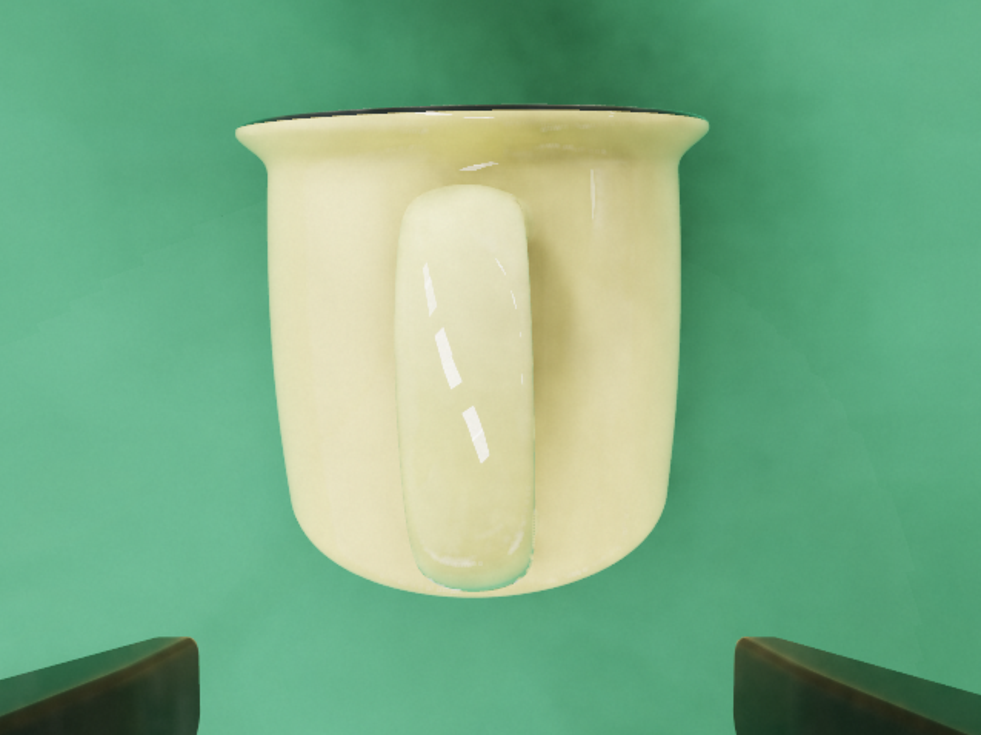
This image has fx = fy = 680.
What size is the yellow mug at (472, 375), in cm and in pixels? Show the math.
True size ≈ 6.7 cm
Endpoints: (472, 104), (472, 597)
Size in the image = 597 - 104 = 493 px
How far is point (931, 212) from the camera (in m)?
0.193
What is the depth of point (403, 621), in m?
0.207
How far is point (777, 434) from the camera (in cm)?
19.9
